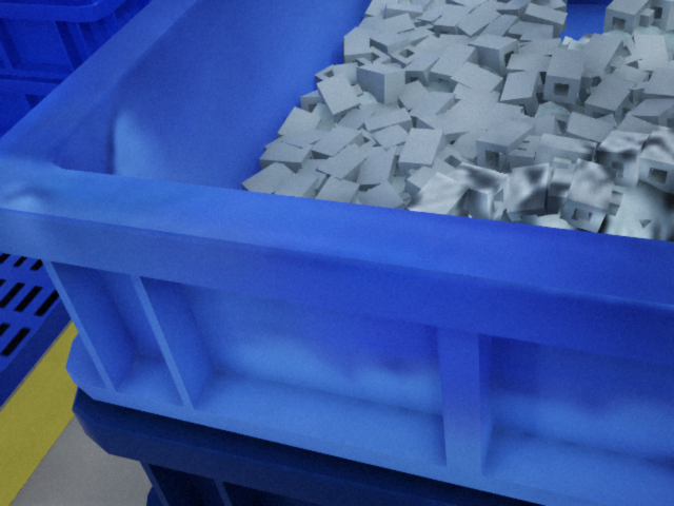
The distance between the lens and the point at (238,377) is 0.316 metres.
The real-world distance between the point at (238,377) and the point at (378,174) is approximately 0.132 metres.
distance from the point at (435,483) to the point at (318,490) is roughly 0.046 metres
